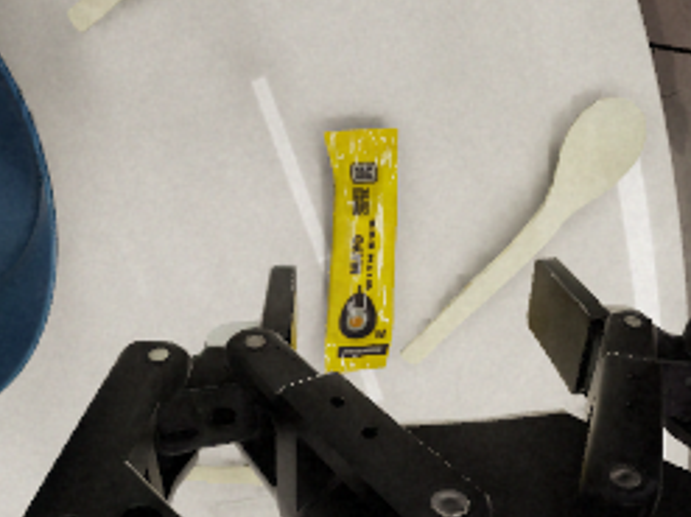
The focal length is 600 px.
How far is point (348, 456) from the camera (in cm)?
7.8
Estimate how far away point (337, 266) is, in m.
0.236
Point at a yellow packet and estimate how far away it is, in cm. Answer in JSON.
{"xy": [370, 319], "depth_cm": 24.3}
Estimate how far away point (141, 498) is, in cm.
7.4
